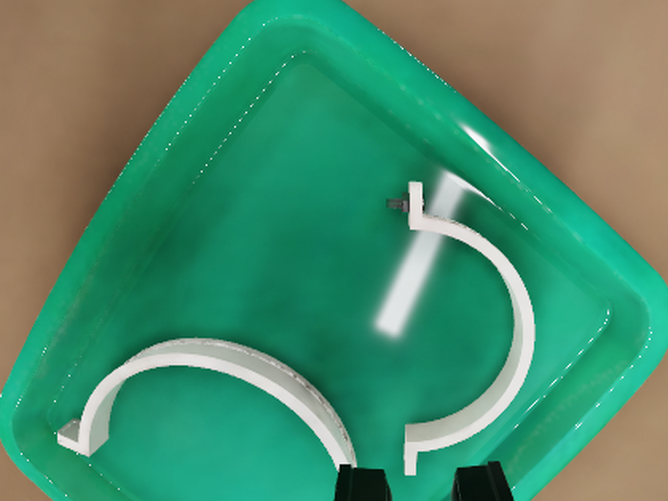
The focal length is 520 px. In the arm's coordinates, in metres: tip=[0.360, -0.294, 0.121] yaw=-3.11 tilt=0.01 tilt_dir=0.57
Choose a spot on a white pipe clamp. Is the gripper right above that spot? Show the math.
White pipe clamp: pixel (522, 339)
Where the gripper would land: (412, 375)
Offset right in the picture ≈ 0.052 m
Offset up in the picture ≈ 0.025 m
Picture right, in the arm's axes = (cos(yaw), sin(yaw)) = (cos(-3.11), sin(-3.11)) = (-1.000, -0.032)
Picture up, in the arm's axes = (-sin(yaw), cos(yaw)) = (0.032, -1.000)
Move = offset right × picture right + offset up × picture up = 0.052 × (-1.000, -0.032) + 0.025 × (0.032, -1.000) = (-0.051, -0.027) m
New position = tip + move = (0.360, -0.294) + (-0.051, -0.027) = (0.309, -0.321) m
Length of the move = √((-0.051)² + (-0.027)²) = 0.058 m
Lined up (within 0.02 m)? 0.058 ≥ 0.02, so no
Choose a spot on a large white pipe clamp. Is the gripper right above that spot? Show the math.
Large white pipe clamp: pixel (251, 364)
Where the gripper would land: (412, 375)
Offset right in the picture ≈ -0.081 m
Offset up in the picture ≈ 0.011 m
Picture right, in the arm's axes = (cos(yaw), sin(yaw)) = (cos(-3.11), sin(-3.11)) = (-1.000, -0.032)
Picture up, in the arm's axes = (-sin(yaw), cos(yaw)) = (0.032, -1.000)
Move = offset right × picture right + offset up × picture up = -0.081 × (-1.000, -0.032) + 0.011 × (0.032, -1.000) = (0.081, -0.008) m
New position = tip + move = (0.360, -0.294) + (0.081, -0.008) = (0.441, -0.302) m
Length of the move = √(0.081² + (-0.008)²) = 0.081 m
Lined up (within 0.02 m)? 0.081 ≥ 0.02, so no
